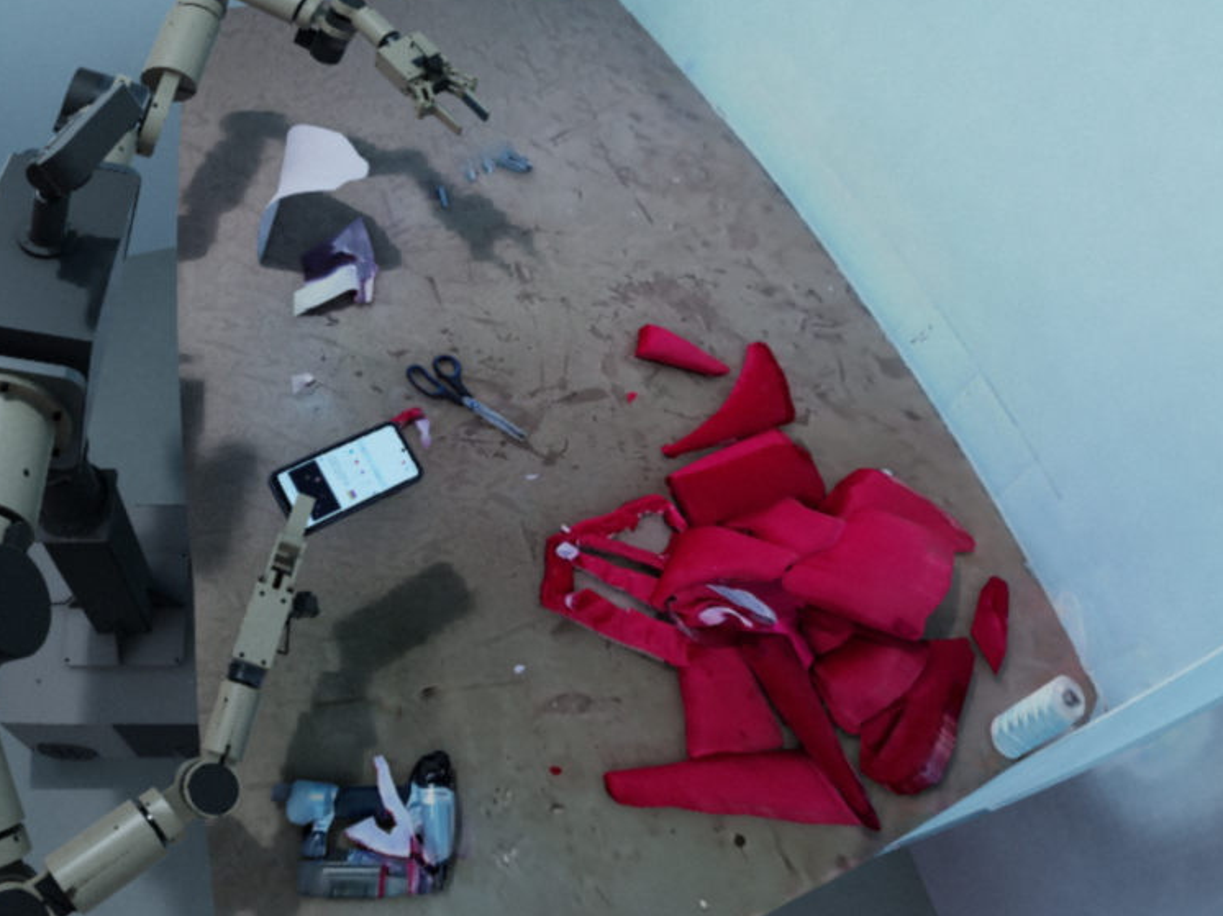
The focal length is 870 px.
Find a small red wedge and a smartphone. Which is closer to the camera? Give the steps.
Small red wedge: at (669, 349), depth ≈ 146.6 cm
Smartphone: at (345, 466), depth ≈ 94.9 cm
Compare the depths: 94.9 < 146.6
Answer: smartphone
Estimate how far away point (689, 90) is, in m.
1.991
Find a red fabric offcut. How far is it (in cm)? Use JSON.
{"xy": [594, 615], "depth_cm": 119.3}
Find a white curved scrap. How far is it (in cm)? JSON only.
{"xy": [336, 156], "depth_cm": 127.8}
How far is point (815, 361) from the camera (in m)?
1.559
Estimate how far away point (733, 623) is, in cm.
122.5
